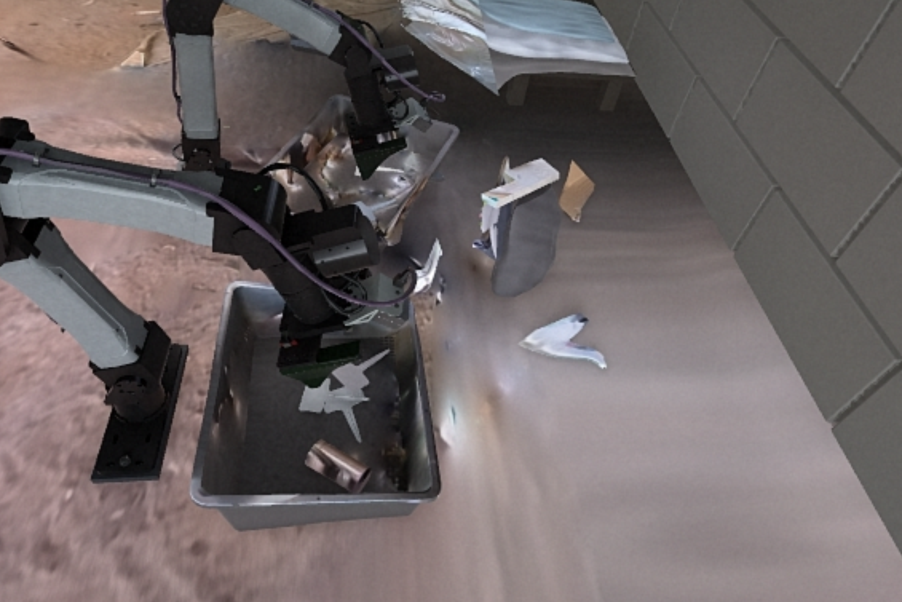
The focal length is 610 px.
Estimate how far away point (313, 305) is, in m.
0.705
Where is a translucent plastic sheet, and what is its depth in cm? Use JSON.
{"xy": [463, 43], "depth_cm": 142.9}
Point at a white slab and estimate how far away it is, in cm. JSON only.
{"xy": [519, 187], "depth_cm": 104.7}
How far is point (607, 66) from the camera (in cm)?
152.1
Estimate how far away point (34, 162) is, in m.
0.549
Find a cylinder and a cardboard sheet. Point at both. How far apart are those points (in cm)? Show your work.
Cylinder: pixel (355, 475), depth ≈ 81.5 cm
Cardboard sheet: pixel (575, 190), depth ≈ 139.5 cm
Gap across the image ≈ 58.6 cm
Depth gap = 139.5 - 81.5 = 58.0 cm
Straight-line distance = sqrt(gap across the image^2 + depth gap^2) = sqrt(58.6^2 + 58.0^2) = 82.4 cm
